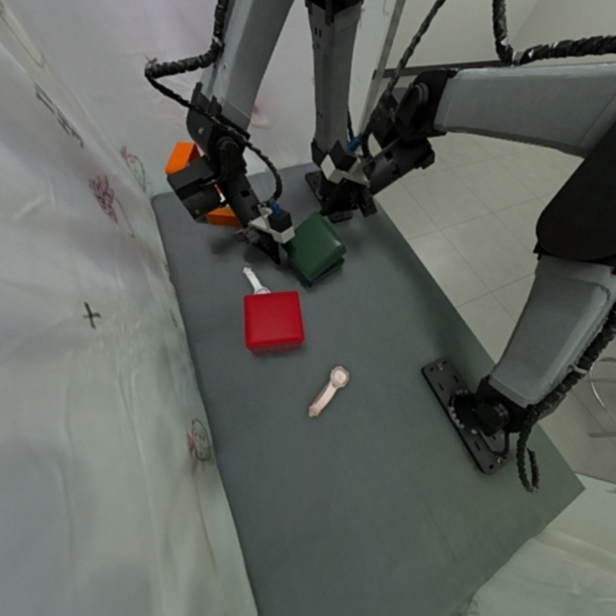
[request] Depth estimate for the red watch case at <263, 312>, please. Measure in centimeters. Leave out the unit.
[reply] 36.9
[request] Say the depth of the pink watch at <340, 373>. Measure in centimeters. Leave out the unit.
[reply] 40.3
[request] Which is nearer in depth, the surface at <416, 353> or the surface at <240, 414>?
[reply] surface at <240, 414>
[request] Depth to the surface at <492, 517>, please. Measure in centimeters. Leave out the unit.
[reply] 35.2
[request] The green watch case at <314, 237> and the pink watch at <340, 373>: distance, in centimeters? Leave out the unit.
[reply] 27.7
[request] If you stretched a string from the red watch case at <263, 312> straight to the surface at <200, 496>, how long would it be, in centimeters? Leave out the unit.
[reply] 25.5
